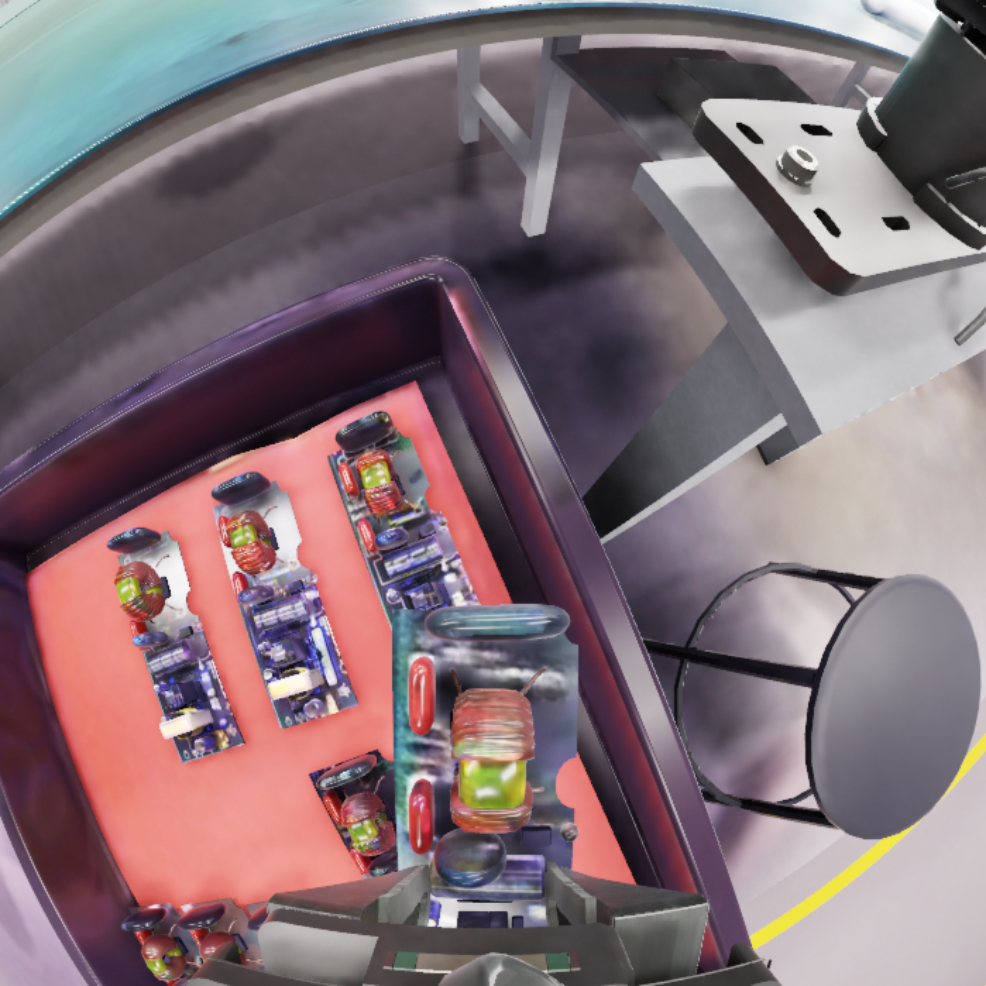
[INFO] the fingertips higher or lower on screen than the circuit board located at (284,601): lower
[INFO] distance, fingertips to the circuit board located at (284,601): 23 cm
